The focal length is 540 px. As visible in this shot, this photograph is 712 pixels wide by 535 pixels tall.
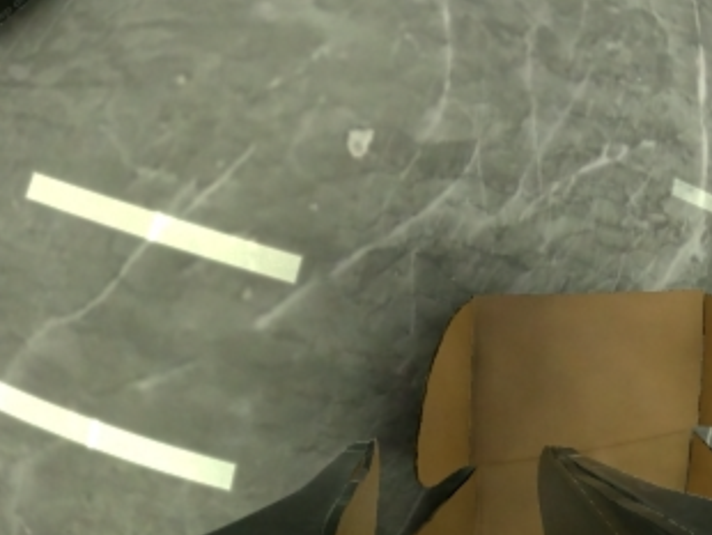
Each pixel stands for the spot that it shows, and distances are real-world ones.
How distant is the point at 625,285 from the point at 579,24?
0.353 feet

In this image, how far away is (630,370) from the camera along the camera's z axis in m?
0.184

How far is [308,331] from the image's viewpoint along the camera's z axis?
0.558 feet

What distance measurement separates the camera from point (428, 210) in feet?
0.582

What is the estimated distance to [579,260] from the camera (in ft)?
0.607

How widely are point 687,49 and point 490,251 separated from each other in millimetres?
142

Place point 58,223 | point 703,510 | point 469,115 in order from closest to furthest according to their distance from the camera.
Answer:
1. point 703,510
2. point 58,223
3. point 469,115

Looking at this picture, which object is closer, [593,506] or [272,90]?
[593,506]

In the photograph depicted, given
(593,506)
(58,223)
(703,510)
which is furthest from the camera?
(58,223)

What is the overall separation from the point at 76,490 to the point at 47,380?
3.8cm

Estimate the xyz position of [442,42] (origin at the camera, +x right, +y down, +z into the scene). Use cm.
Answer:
(3.0, -8.1, 18.0)

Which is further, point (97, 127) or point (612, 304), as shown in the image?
point (612, 304)

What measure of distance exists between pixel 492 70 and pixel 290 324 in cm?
11.5

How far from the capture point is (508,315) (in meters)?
0.177

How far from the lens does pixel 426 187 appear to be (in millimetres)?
177

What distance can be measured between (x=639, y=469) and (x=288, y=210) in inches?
6.58

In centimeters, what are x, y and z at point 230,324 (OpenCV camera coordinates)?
(-3.9, 1.8, 16.7)

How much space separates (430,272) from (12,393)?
0.149 metres

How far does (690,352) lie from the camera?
189 millimetres

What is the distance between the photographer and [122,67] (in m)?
0.164

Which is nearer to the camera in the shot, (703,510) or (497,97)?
(703,510)

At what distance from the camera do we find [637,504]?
0.198ft

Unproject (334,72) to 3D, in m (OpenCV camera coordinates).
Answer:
(-0.008, -0.066, 0.174)
